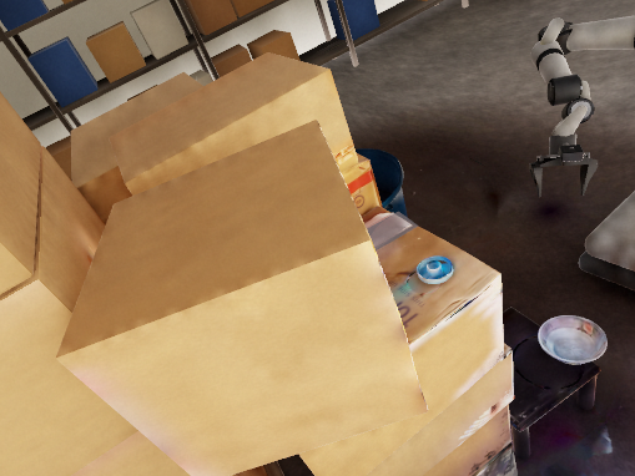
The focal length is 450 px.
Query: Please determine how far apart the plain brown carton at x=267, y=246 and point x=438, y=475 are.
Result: 31.1 inches
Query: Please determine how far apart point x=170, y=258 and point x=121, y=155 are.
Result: 17.1 inches
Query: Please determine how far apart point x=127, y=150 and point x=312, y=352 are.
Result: 23.0 inches
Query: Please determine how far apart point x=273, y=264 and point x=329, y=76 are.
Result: 19.7 inches
